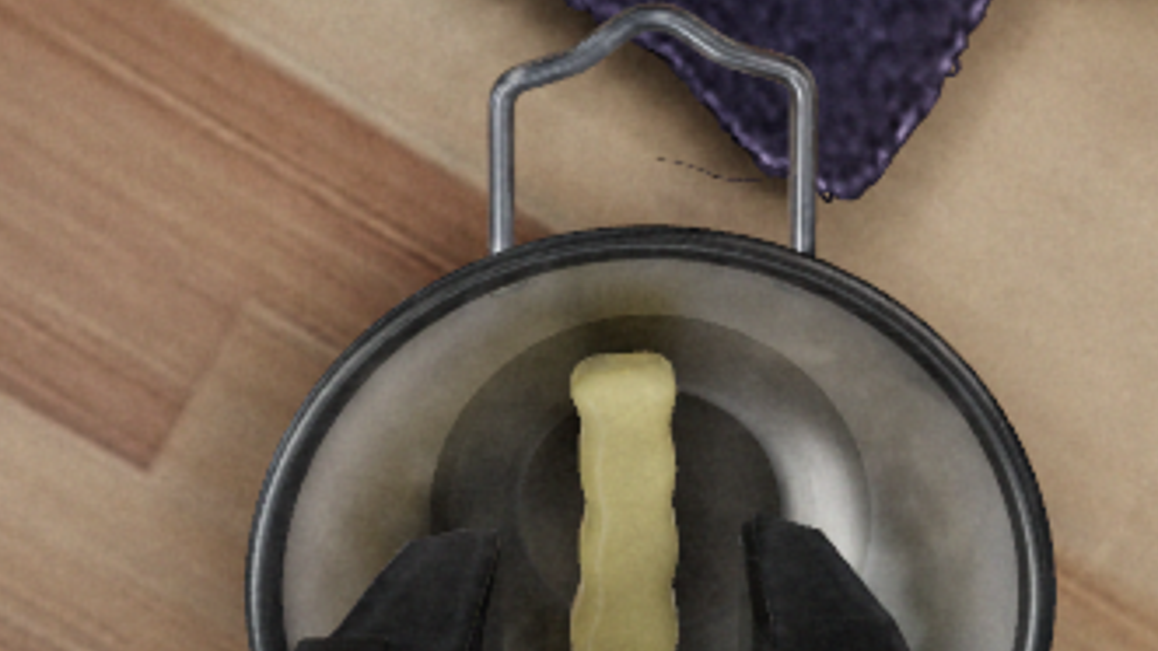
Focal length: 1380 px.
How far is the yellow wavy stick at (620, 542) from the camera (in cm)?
18.5
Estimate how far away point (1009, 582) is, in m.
0.169
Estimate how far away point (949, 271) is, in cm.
18.7
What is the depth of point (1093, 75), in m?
0.181
